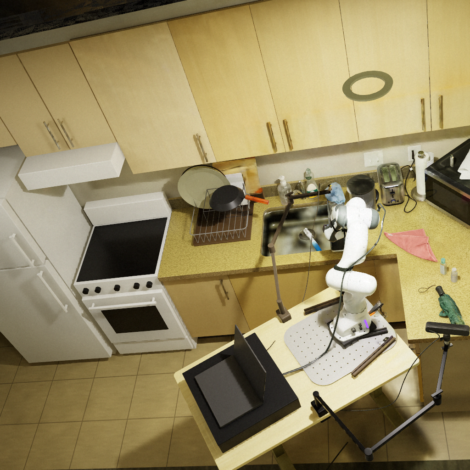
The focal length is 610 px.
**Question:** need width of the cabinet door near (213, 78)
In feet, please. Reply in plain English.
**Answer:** About 1.4 feet, judging by the image.

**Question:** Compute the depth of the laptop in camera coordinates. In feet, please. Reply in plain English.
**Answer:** The laptop sits about 10.2 feet away.

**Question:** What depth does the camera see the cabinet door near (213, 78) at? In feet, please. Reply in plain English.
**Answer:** I'd say 10.6 feet.

